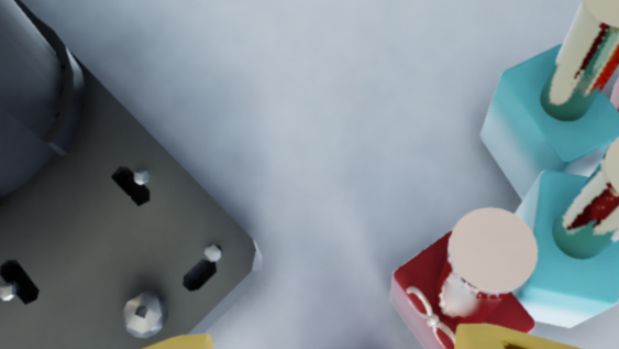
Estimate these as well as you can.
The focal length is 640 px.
**What's the 3D distance the spot at pixel (196, 220) to the spot at pixel (28, 344)? Answer in a sentence.**
Measured point to point, the spot at pixel (196, 220) and the spot at pixel (28, 344) are 2.2 inches apart.

**What's the distance to the spot at pixel (15, 87) from the camera position? Answer in a sentence.**
The z-distance from the camera to the spot at pixel (15, 87) is 6.6 inches.

**how far apart the spot at pixel (31, 238) and the spot at pixel (15, 87)
Answer in a sentence.**
distance from the spot at pixel (31, 238) to the spot at pixel (15, 87) is roughly 1.7 inches

**Has the spot at pixel (77, 123) got more than 10 inches of space between it and the camera? Yes or no?**
no

**From where this photo was taken, how far away is the spot at pixel (196, 220)? Tell me briefly.**
The spot at pixel (196, 220) sits 7.1 inches from the camera.

**So is the spot at pixel (28, 344) further from the camera than 4 inches, would you say? Yes or no?**
yes

**What is the distance between the camera and the spot at pixel (31, 238)? Answer in a sentence.**
Seen from the camera, the spot at pixel (31, 238) lies at a depth of 7.2 inches.

**Q: distance between the spot at pixel (73, 283) and the spot at pixel (77, 123)? Answer in a sentence.**
distance from the spot at pixel (73, 283) to the spot at pixel (77, 123) is roughly 1.9 inches

